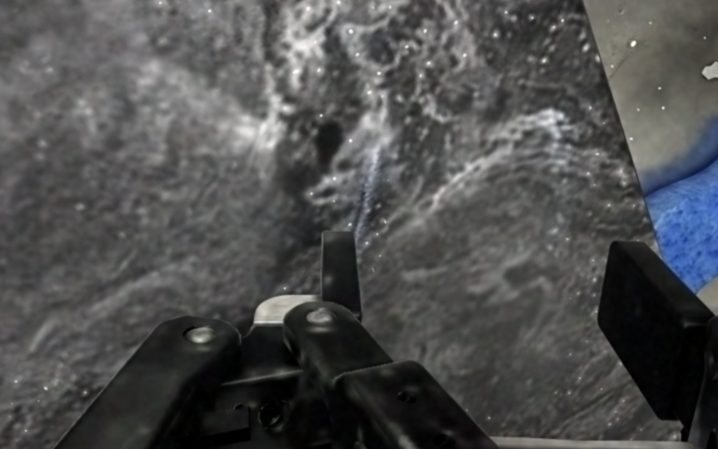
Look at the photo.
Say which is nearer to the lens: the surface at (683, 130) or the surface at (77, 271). surface at (77, 271)
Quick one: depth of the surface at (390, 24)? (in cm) 25.4
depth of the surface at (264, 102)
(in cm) 24.8
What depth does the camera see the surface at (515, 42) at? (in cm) 27.0
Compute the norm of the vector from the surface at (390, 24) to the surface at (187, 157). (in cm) 8.2
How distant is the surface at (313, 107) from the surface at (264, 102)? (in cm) 1.7
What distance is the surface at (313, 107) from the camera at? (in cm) 25.4
